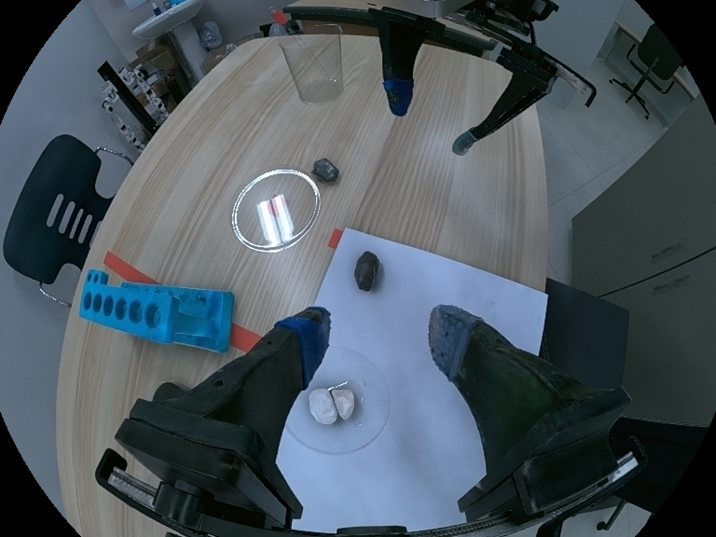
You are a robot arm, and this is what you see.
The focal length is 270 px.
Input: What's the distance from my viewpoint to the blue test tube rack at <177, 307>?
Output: 16.1 centimeters
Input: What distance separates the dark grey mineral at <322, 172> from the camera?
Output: 25.1 centimeters
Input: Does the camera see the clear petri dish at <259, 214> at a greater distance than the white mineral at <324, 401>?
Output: yes
